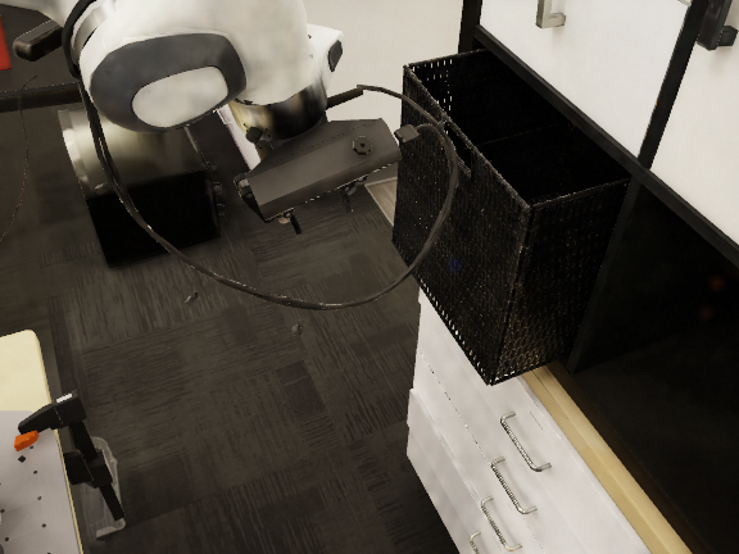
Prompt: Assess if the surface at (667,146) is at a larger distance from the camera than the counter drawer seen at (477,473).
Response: No.

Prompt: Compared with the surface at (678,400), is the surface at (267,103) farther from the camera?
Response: No.

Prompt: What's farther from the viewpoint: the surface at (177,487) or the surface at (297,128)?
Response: surface at (177,487)

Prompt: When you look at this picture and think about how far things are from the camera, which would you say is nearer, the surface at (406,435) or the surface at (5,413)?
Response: surface at (5,413)

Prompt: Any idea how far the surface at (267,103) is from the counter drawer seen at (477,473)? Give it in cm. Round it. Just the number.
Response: 97

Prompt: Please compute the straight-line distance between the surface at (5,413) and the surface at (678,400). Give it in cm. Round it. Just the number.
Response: 95

